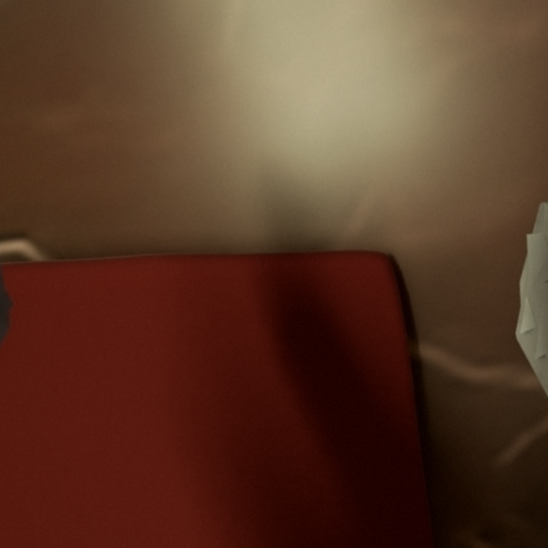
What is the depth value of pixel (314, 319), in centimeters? It's 14 cm away.
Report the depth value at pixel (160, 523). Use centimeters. Estimated at 16 cm.
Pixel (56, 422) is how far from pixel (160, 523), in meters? Around 0.03 m.
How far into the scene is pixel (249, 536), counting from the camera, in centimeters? Somewhere near 15 cm.
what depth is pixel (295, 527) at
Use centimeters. It's about 15 cm away.
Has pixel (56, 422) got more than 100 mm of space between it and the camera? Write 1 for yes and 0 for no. 1
